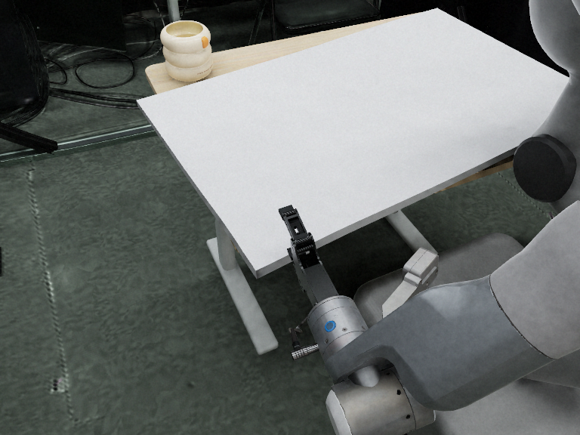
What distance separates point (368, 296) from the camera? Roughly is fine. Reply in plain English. 110 cm, roughly.
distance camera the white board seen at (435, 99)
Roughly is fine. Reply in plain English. The white board seen at (435, 99) sits about 98 cm away.
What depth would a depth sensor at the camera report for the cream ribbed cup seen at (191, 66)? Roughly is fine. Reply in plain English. The cream ribbed cup seen at (191, 66) sits about 104 cm away.
